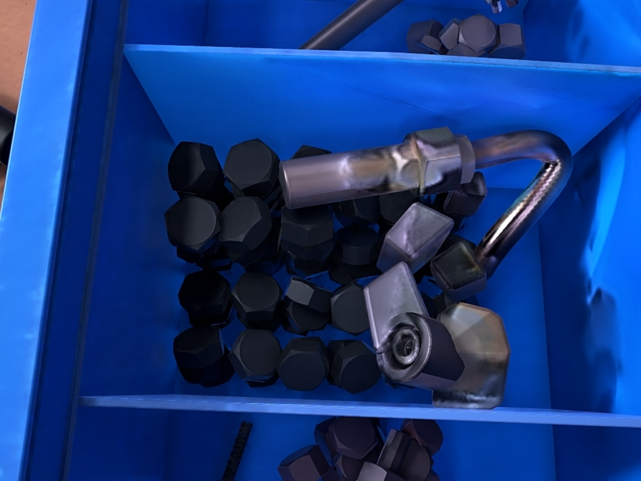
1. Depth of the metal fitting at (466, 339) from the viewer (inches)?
7.4 inches
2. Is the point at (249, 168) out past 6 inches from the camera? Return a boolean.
True
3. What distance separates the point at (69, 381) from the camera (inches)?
6.0 inches
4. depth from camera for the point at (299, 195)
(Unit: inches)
7.8 inches
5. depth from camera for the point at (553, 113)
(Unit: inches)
8.5 inches
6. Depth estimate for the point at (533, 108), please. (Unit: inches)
8.4 inches
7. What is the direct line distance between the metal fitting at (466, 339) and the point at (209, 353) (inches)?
4.1 inches
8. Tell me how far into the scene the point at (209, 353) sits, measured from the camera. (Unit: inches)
9.3 inches
